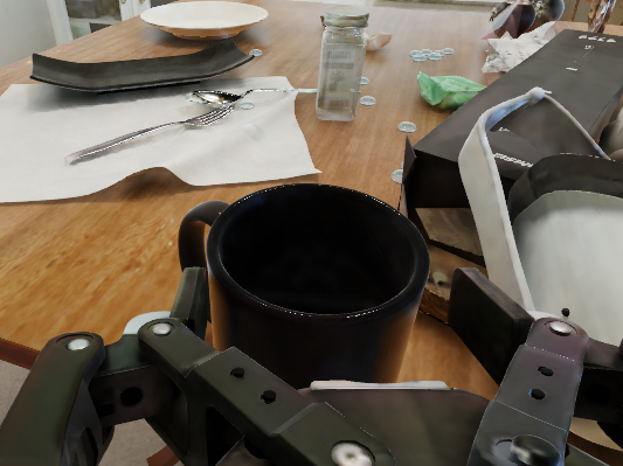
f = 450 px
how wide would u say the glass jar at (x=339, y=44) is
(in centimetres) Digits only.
4.3
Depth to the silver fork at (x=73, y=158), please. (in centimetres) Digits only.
40.5
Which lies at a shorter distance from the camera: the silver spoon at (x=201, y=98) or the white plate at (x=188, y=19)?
silver spoon
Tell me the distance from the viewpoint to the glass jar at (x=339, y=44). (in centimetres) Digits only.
44.1
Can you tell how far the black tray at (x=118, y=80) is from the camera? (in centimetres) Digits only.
56.1
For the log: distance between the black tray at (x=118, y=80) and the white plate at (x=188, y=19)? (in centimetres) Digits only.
34.7
